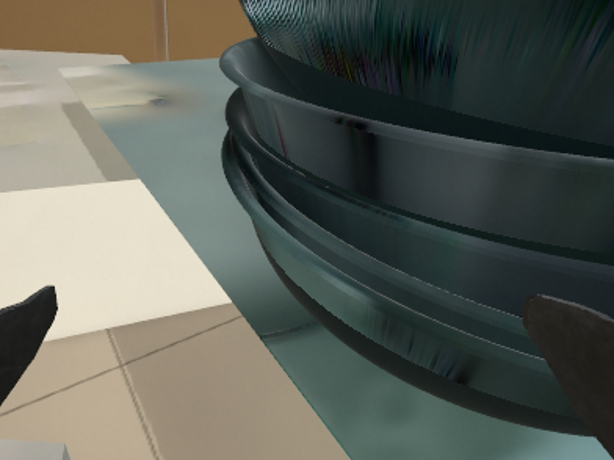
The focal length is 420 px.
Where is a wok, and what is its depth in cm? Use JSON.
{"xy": [517, 379], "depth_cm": 14.2}
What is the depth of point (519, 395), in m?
0.148
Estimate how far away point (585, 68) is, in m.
0.095
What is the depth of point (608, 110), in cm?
10.0
